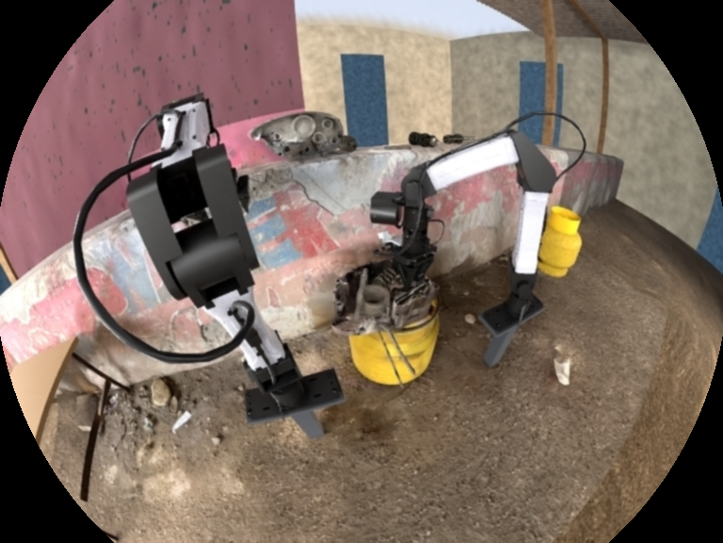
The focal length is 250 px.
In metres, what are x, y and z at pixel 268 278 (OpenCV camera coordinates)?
(-0.276, 0.021, 0.720)

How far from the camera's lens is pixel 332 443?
58.3 centimetres

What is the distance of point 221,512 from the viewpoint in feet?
1.25

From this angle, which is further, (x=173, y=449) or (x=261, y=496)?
(x=173, y=449)

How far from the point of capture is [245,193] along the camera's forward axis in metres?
0.42

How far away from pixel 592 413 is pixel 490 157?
0.86m

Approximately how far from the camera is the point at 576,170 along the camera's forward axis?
48.08 inches

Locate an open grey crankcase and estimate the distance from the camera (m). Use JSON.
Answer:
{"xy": [354, 300], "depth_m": 0.645}

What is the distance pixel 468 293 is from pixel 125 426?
1537mm

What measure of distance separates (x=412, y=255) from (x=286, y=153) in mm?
442

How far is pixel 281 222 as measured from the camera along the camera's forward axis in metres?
0.65

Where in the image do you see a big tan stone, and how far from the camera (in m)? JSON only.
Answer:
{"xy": [160, 390], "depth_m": 0.626}

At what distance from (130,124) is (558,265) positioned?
1.81 m

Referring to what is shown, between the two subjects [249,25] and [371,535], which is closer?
[371,535]

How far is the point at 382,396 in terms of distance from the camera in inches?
27.52

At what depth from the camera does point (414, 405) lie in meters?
0.66

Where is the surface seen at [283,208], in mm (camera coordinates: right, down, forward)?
(-205, -166, 634)

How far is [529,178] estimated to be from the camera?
37.0 cm

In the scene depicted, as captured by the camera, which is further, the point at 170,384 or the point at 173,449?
the point at 170,384
